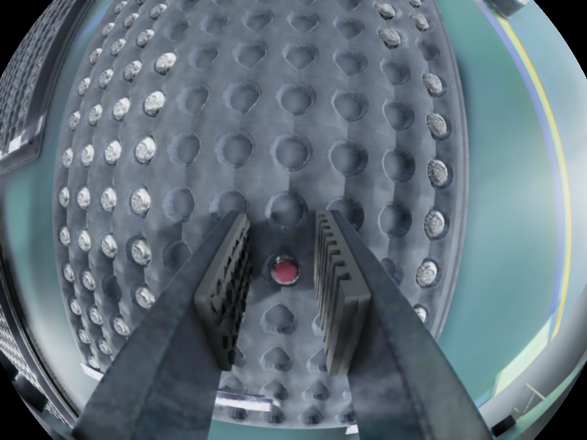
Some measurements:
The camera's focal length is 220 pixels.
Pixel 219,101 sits 0.066 meters from the camera.
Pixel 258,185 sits 0.069 meters from the camera.
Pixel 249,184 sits 0.069 meters from the camera.
